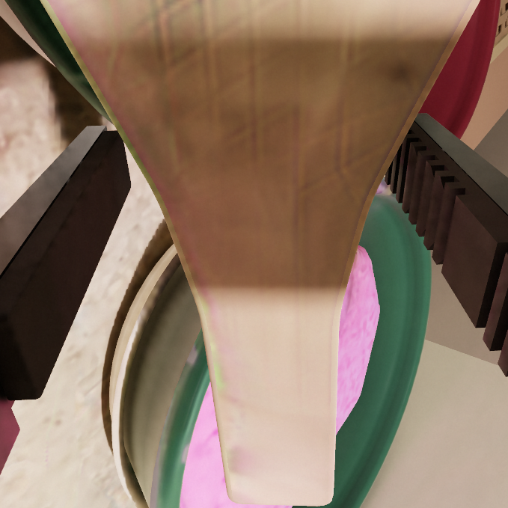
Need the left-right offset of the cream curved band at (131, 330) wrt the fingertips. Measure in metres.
0.087 m left, approximately.

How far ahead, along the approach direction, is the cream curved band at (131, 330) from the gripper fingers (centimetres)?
19.5 cm or so.

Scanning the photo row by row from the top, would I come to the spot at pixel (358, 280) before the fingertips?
No.

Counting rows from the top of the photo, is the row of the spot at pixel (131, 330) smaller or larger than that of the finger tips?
The row number is larger for the spot at pixel (131, 330).

